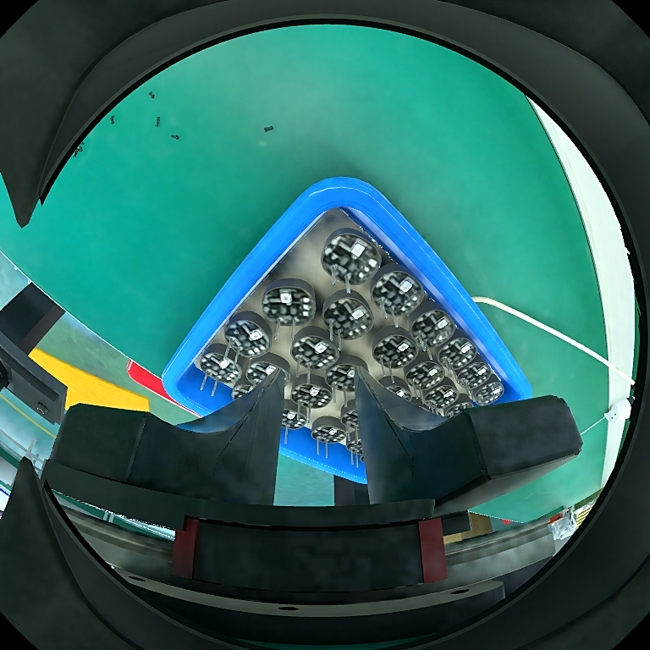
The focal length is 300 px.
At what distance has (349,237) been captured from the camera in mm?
128

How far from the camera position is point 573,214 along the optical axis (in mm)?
127

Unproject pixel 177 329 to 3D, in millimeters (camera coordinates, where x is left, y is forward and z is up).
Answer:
(96, 178, -3)

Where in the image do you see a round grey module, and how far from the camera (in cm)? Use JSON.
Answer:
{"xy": [329, 431], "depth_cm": 21.8}

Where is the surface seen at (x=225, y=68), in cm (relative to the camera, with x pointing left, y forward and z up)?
(4.3, 9.1, 11.2)

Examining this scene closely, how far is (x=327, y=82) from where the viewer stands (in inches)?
3.86

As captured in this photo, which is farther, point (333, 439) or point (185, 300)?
point (333, 439)

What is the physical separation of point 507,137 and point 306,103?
98 millimetres

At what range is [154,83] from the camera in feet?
0.296

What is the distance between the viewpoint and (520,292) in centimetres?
16.2

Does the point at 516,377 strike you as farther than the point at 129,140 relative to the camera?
Yes

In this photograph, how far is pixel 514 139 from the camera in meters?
0.107

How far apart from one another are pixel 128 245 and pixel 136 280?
24 mm

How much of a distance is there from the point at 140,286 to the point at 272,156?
11.0cm

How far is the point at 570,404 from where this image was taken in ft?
0.810

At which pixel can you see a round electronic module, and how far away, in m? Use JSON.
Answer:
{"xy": [453, 355], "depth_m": 0.173}

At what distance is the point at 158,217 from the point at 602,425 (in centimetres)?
57.3

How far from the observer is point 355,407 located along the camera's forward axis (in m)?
0.203
